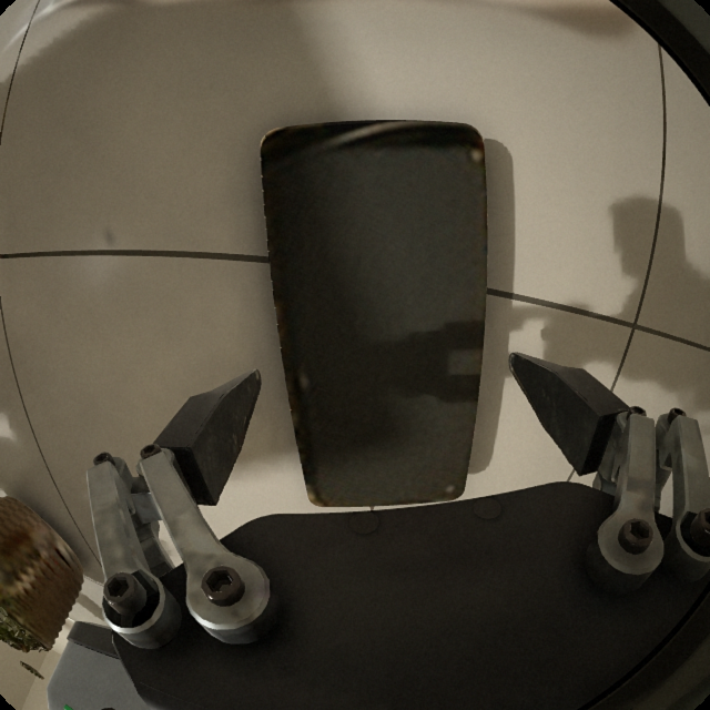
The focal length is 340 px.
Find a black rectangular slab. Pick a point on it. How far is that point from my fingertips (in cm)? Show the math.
Where the fingertips would meet: pixel (385, 356), depth: about 13.9 cm
Black rectangular slab: pixel (365, 358), depth: about 13.9 cm
Forward = object depth - fingertip depth = 13.9 - 13.9 = 0.0 cm
Right of the fingertips: about -0.8 cm
Down from the fingertips: about 0.1 cm
Straight-line distance = sqrt(forward^2 + right^2 + down^2) = sqrt(0.0^2 + (-0.8)^2 + 0.1^2) = 0.8 cm
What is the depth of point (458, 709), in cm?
2.0
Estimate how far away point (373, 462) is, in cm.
16.0
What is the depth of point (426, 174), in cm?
11.1
